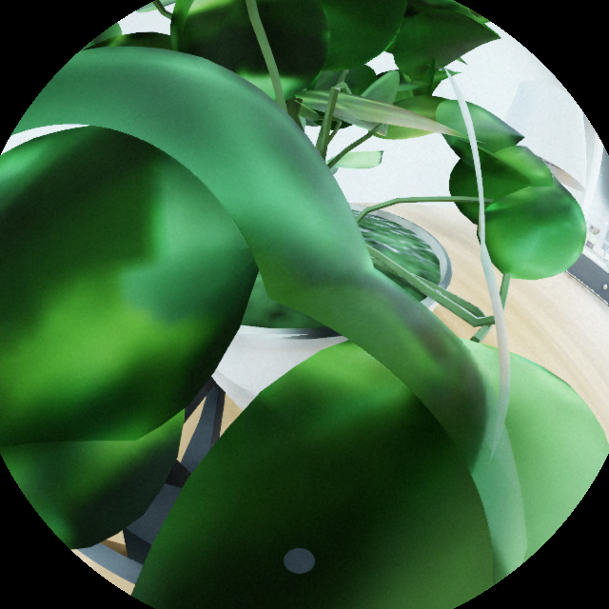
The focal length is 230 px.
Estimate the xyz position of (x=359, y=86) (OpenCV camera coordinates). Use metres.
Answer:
(0.025, -0.101, 0.073)

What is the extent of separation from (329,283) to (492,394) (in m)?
0.024

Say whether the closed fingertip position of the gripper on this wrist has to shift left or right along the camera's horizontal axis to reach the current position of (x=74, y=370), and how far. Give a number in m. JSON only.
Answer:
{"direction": "left", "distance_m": 0.019}

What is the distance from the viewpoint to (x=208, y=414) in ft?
0.311

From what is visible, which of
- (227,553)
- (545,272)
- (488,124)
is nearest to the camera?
(227,553)

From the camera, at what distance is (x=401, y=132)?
9.5 centimetres

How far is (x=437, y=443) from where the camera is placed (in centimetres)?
1.6

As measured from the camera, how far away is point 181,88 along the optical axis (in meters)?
0.012

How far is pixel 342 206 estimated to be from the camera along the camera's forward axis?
0.035 meters

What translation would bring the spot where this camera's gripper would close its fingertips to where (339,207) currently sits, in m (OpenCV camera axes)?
(0.007, -0.044, -0.082)

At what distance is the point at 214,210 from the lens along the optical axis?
0.019 meters

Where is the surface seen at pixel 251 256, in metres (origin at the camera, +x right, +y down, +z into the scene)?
(-0.005, -0.004, 0.020)

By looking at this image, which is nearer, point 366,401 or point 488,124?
point 366,401

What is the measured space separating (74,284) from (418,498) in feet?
0.103

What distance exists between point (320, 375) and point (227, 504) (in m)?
0.016

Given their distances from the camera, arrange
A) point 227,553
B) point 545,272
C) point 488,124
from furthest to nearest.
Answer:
point 488,124 → point 545,272 → point 227,553

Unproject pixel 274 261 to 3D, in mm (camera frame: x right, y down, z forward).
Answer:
(-2, -4, 19)

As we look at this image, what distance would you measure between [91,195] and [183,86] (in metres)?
0.013

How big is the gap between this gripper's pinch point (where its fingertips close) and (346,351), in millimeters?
89

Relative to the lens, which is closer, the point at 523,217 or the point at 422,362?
the point at 422,362

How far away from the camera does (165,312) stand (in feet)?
0.058

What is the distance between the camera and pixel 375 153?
126 millimetres

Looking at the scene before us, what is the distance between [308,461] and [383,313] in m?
0.017

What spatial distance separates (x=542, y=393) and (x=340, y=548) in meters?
0.028

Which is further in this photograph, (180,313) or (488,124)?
(488,124)

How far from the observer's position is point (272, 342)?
3.9 centimetres
